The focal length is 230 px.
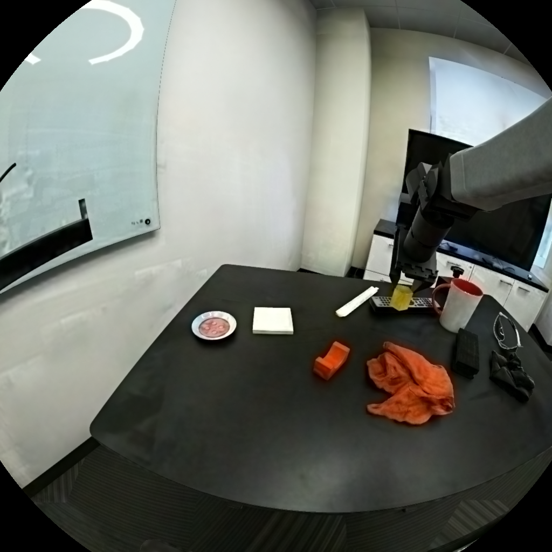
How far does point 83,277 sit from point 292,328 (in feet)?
2.41

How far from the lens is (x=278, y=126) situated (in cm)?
137.6

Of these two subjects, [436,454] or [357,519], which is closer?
[436,454]

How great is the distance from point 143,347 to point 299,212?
5.621 feet

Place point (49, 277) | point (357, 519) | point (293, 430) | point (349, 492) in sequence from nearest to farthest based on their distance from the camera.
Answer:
point (349, 492)
point (293, 430)
point (49, 277)
point (357, 519)

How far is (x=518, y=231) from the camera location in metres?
1.11

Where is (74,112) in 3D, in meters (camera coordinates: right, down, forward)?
(-0.603, -0.488, 0.364)

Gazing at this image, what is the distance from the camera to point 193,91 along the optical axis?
2.408 ft

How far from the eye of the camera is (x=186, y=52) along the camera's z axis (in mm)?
595

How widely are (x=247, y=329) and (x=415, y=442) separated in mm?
354

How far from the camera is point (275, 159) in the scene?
147.1 centimetres

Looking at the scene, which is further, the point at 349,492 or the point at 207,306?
the point at 207,306

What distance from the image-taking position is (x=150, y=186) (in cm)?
72.6

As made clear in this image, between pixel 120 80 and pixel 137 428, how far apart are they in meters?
0.94

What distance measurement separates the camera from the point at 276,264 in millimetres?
1933

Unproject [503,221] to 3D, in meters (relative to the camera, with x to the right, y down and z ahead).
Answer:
(1.877, -0.446, 1.177)

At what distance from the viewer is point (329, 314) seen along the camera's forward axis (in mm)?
494

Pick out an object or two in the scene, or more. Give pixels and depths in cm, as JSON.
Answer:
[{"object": "orange cloth", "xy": [426, 387], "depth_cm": 26.6}, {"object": "white notepad", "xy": [275, 321], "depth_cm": 45.0}, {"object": "long white strip", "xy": [359, 298], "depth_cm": 54.7}, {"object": "white red mug", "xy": [462, 300], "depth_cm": 38.8}, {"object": "small white red dish", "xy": [221, 323], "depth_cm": 44.1}, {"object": "yellow block", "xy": [402, 298], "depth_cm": 39.8}]
